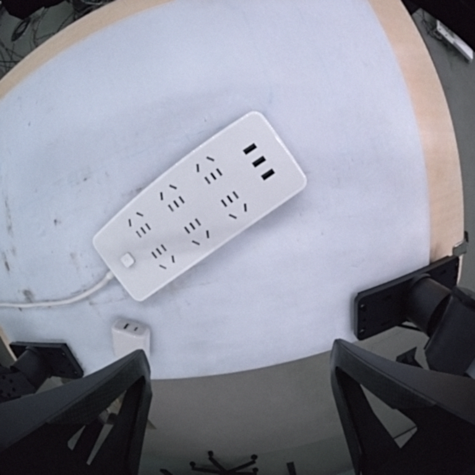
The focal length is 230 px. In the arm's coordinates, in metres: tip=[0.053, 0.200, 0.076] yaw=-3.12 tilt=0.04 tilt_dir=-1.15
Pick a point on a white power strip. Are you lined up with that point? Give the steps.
White power strip: at (216, 186)
Where the gripper would land: (235, 254)
Offset right in the image ≈ -0.013 m
Offset up in the image ≈ 0.071 m
Image right, in the arm's axes = (cos(yaw), sin(yaw)) = (cos(-3.12), sin(-3.12)) = (-1.000, -0.022)
Image up, in the arm's axes = (-sin(yaw), cos(yaw)) = (0.022, -1.000)
Move = offset right × image right + offset up × image up = -0.013 × (-1.000, -0.022) + 0.071 × (0.022, -1.000) = (0.015, -0.071) m
New position = tip + move = (0.053, 0.200) + (0.015, -0.071) = (0.068, 0.129) m
Length of the move = √(0.015² + (-0.071)²) = 0.073 m
Lined up (within 0.02 m)? 0.073 ≥ 0.02, so no
